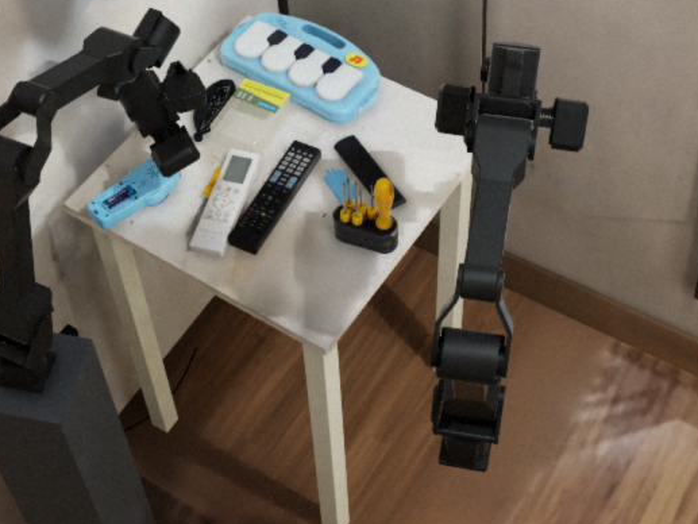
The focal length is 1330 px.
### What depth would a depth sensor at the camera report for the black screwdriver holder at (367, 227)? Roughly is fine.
6 ft

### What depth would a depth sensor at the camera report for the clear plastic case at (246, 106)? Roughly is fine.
7 ft

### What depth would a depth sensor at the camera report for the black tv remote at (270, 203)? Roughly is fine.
7 ft

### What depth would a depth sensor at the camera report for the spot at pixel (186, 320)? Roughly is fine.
9 ft

